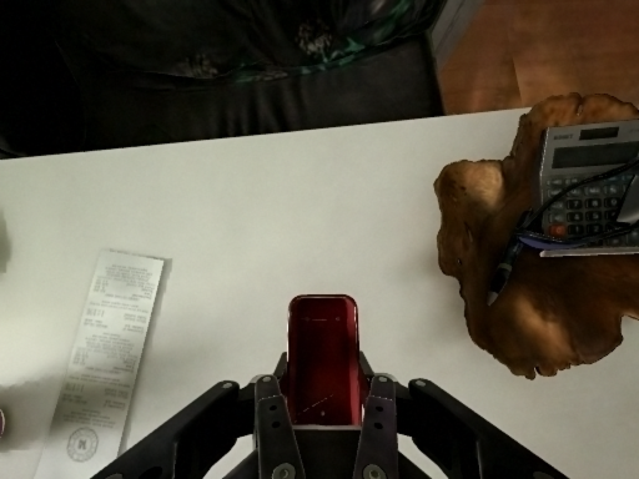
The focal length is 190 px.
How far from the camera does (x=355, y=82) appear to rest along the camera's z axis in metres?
0.502

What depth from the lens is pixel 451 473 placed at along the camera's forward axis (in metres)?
0.078

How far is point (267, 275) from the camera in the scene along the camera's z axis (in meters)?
0.233

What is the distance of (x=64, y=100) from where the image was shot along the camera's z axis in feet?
1.297

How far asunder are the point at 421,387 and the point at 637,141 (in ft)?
1.147

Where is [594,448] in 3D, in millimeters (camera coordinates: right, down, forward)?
(303, 230, 214)

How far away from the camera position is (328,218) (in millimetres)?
243

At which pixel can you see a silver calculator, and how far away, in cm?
(567, 157), 21.2 cm

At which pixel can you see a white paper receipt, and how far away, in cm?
(97,402), 21.2 cm

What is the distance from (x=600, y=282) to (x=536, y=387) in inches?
5.32

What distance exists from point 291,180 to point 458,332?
0.273 metres

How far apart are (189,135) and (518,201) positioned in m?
0.650

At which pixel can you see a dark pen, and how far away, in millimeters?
(498, 276), 206 millimeters

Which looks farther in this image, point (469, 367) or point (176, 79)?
point (176, 79)

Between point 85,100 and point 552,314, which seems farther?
point 85,100

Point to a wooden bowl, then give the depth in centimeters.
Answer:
(557, 312), 19.2 centimeters

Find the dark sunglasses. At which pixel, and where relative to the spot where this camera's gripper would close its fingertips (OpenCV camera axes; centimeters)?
(625, 212), offset (31.4, -12.4, 5.0)

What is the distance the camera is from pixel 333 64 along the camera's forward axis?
50.8 cm

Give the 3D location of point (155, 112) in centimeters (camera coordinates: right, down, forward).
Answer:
(-41.2, -31.8, 48.7)

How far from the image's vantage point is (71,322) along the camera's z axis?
0.224m

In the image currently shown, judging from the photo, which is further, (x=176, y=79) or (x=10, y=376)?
(x=176, y=79)

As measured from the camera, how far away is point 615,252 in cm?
21.1
